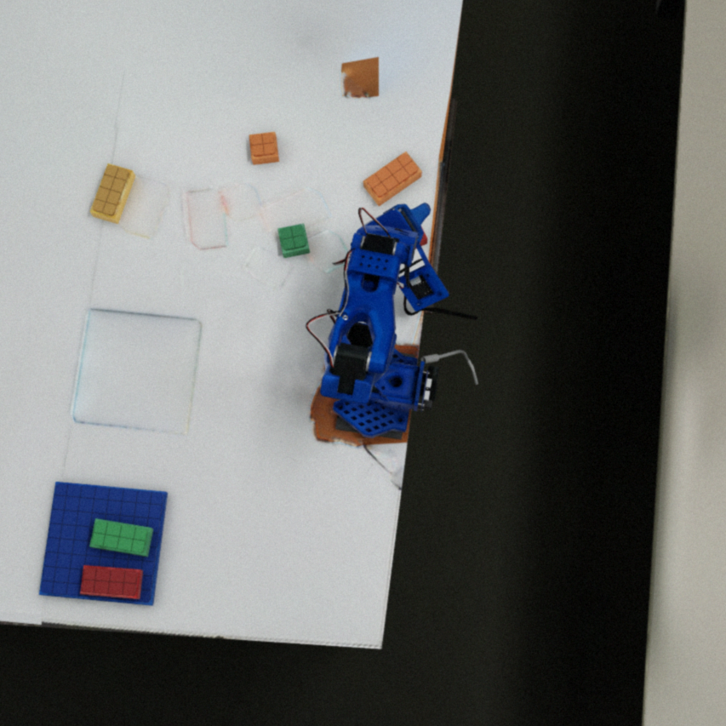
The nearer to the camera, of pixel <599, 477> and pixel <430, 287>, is pixel <430, 287>.
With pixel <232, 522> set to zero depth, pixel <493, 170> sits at 0.85 m.
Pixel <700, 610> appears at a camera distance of 1.56 m.
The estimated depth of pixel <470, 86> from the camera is 2.45 m.
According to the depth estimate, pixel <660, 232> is 2.38 m from the camera.
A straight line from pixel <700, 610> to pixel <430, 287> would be 0.48 m long.
